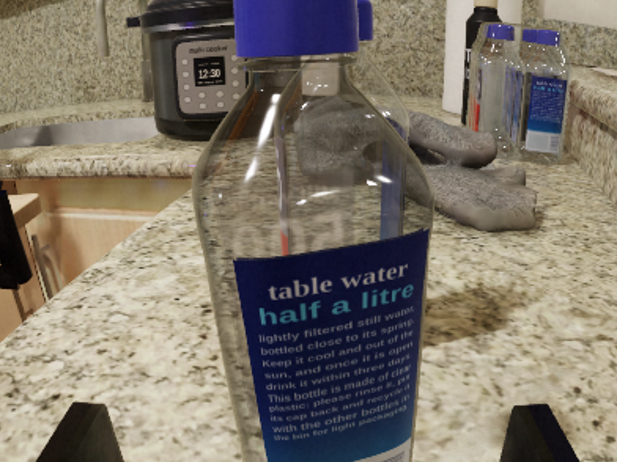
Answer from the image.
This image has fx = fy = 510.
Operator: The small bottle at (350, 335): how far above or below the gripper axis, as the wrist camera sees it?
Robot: Up by 1.0 cm.
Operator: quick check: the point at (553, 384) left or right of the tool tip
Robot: Right.
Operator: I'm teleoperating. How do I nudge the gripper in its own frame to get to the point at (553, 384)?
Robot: Right by 12.2 cm, down by 7.3 cm, forward by 11.0 cm.
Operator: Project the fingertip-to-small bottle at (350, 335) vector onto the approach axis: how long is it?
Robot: 1.6 cm.
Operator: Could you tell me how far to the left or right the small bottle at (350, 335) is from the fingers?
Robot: Right by 1.0 cm.
